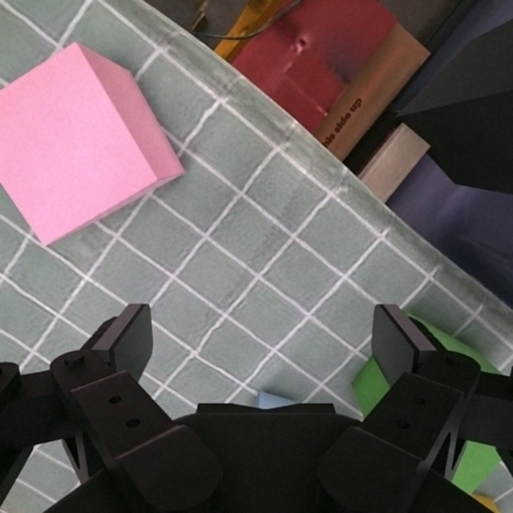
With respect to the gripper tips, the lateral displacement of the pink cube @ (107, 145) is 7 centimetres to the left.
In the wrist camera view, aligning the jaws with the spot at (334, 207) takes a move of 5 centimetres to the right and 3 centimetres up.
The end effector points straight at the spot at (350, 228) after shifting 6 centimetres to the right and 1 centimetre up.
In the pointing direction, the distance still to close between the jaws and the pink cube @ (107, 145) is 5 centimetres.
